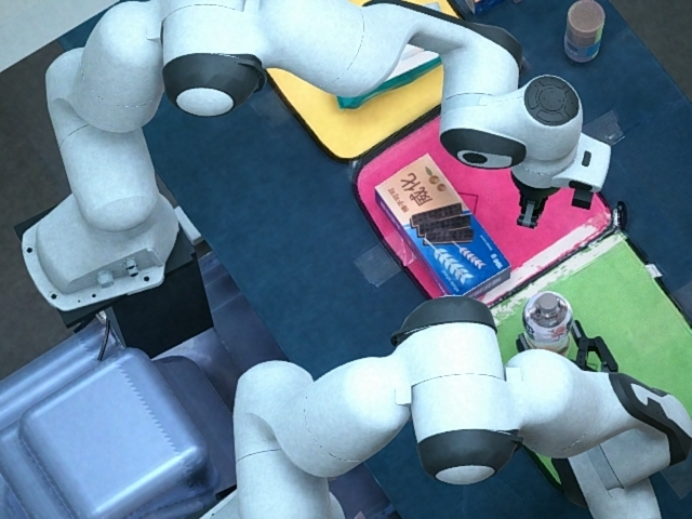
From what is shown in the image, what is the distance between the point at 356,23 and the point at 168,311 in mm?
871

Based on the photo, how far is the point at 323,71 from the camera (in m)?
2.947

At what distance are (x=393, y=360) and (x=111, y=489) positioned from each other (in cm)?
69.2

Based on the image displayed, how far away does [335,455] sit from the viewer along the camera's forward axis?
2877 millimetres

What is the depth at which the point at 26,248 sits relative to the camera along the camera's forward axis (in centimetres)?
352.7

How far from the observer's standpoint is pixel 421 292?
3.501m

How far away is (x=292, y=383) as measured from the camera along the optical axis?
9.951 ft

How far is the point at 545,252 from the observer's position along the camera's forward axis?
3515 millimetres

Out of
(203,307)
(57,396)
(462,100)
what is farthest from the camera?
(203,307)

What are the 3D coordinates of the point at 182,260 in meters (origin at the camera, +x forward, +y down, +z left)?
(3.516, 0.001, 0.233)

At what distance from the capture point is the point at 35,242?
11.574ft

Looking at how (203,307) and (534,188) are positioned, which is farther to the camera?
(203,307)

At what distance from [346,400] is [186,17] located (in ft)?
1.623

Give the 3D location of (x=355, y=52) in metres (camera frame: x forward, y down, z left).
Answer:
(2.946, -0.247, -0.011)

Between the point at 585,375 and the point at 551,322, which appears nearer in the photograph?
the point at 585,375

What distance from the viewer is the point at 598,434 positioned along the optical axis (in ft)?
9.644

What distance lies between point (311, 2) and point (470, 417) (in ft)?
1.742

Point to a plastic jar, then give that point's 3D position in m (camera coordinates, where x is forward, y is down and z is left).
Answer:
[577,49], at (3.577, -0.304, -0.335)
